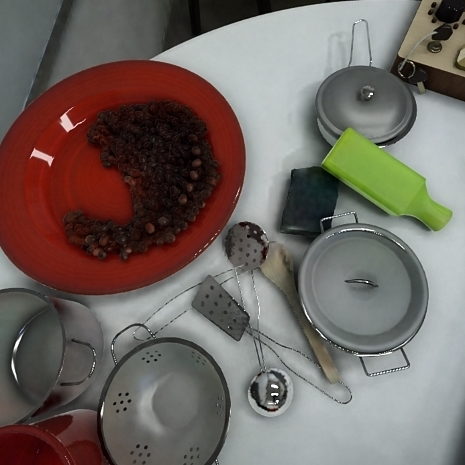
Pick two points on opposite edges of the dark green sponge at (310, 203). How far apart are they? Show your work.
True size ≈ 6.9 cm
Edges: (304, 235), (318, 166)
Size in pixels = √((318 - 304)² + (235 - 166)²) = 70 px
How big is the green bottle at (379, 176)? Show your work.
True size ≈ 12.0 cm
Edges: (334, 145), (446, 223)
Size in pixels = √((446 - 334)² + (223 - 145)²) = 136 px
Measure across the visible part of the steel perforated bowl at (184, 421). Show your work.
True size ≈ 9.5 cm
Edges: (99, 398), (229, 398)
Size in pixels = 229 - 99 = 130 px
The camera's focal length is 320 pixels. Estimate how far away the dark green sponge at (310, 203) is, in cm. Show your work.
Depth = focal length · true size / size in pixels = 320 · 6.9 / 70 = 31.5 cm
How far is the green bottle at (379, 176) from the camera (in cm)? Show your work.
Depth = focal length · true size / size in pixels = 320 · 12.0 / 136 = 28.2 cm
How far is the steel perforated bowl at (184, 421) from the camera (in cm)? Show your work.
Depth = focal length · true size / size in pixels = 320 · 9.5 / 130 = 23.4 cm
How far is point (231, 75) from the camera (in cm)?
37.9
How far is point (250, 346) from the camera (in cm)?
27.9
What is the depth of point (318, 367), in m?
0.270
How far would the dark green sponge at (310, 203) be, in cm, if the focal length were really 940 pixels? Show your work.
Depth = focal length · true size / size in pixels = 940 · 6.9 / 70 = 92.7 cm
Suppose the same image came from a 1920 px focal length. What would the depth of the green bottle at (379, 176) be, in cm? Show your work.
Depth = focal length · true size / size in pixels = 1920 · 12.0 / 136 = 169.4 cm
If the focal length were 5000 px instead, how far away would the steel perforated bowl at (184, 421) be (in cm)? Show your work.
Depth = focal length · true size / size in pixels = 5000 · 9.5 / 130 = 365.4 cm
